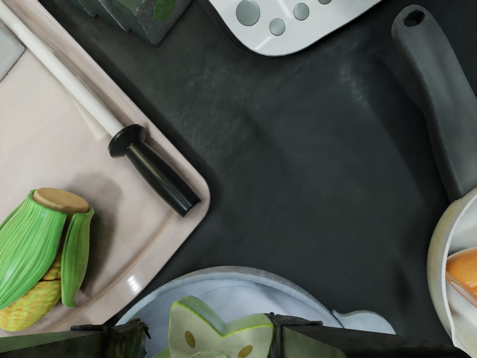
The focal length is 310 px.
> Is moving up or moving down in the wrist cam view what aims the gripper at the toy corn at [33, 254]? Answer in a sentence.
Shift up.
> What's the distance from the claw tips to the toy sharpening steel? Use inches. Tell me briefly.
Looks like 3.4 in.
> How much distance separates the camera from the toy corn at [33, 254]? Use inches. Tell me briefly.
5.9 in or so.
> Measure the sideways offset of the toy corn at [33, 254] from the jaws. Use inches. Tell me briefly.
Something like 3.3 in to the left.
